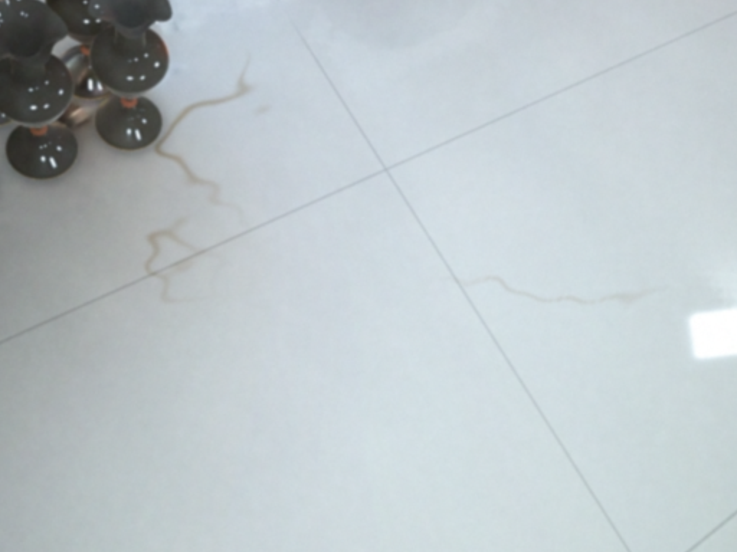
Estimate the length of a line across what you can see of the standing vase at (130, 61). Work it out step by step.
Physical size ≈ 8.6 cm
Edges: (89, 61), (169, 61)
Size in pixels = 169 - 89 = 80 px
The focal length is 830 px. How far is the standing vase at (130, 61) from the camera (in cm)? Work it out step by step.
Depth = focal length * physical size / size in pixels = 830 * 8.6 / 80 = 89.2 cm
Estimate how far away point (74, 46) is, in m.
1.073
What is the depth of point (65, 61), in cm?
105.6
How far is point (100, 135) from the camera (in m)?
1.040
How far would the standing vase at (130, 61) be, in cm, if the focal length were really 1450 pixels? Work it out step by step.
Depth = focal length * physical size / size in pixels = 1450 * 8.6 / 80 = 155.9 cm
